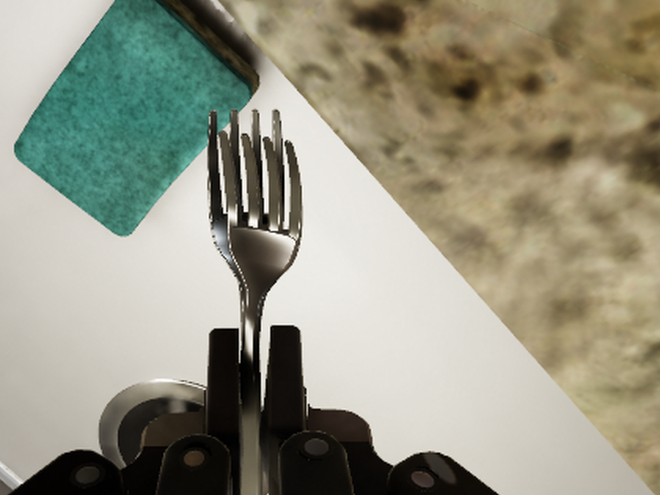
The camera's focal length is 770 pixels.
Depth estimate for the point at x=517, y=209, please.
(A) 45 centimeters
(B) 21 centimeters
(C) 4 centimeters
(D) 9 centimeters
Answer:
(B) 21 centimeters
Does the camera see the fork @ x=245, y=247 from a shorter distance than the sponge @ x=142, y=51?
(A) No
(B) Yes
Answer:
(B) Yes
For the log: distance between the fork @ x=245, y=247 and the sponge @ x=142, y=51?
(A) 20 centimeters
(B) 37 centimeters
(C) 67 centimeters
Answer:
(A) 20 centimeters
